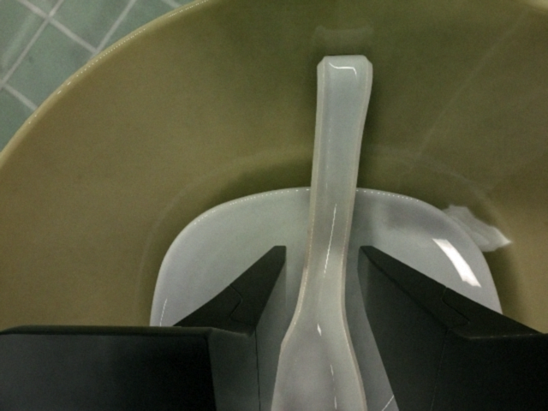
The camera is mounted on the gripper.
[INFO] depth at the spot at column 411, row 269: 3.3 inches.
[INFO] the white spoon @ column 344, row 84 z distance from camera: 3.6 inches.
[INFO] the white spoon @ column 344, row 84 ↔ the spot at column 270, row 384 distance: 3.2 inches.
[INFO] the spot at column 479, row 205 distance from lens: 4.6 inches.
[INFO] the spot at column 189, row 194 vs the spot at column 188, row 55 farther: The spot at column 189, row 194.
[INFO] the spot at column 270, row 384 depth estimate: 3.0 inches.
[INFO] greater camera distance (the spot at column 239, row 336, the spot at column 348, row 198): The spot at column 348, row 198.
